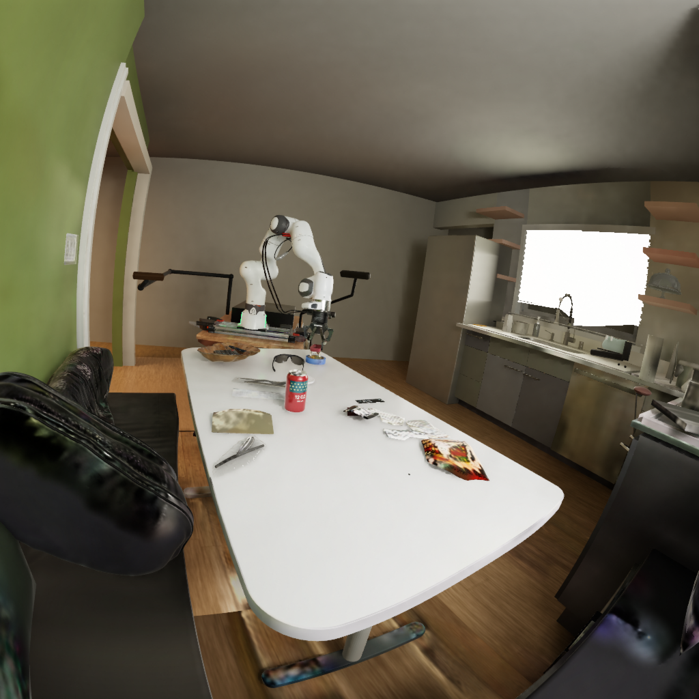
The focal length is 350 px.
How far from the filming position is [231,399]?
1.058 m

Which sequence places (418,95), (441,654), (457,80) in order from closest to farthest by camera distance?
(441,654)
(457,80)
(418,95)

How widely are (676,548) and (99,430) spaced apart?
5.238ft

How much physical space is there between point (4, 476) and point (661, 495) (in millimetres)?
1582

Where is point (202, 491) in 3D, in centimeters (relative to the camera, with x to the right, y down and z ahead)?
(-74.4, 72.0, 156.3)

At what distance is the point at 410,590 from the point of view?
1.395 feet

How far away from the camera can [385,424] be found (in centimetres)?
104.1

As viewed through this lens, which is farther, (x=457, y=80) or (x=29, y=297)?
(x=457, y=80)

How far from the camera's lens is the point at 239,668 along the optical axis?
2.381 ft

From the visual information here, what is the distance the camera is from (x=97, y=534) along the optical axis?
17.40 inches

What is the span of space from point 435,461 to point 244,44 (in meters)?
2.340

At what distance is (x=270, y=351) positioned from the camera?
174.7 cm

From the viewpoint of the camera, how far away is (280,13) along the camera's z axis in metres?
1.172

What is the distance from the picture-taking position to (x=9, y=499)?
1.106ft

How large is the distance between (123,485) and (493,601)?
1.407m

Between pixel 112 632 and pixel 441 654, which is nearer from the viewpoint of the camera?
pixel 112 632

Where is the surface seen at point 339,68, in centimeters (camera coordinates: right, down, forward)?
(-6.3, -179.3, 173.0)
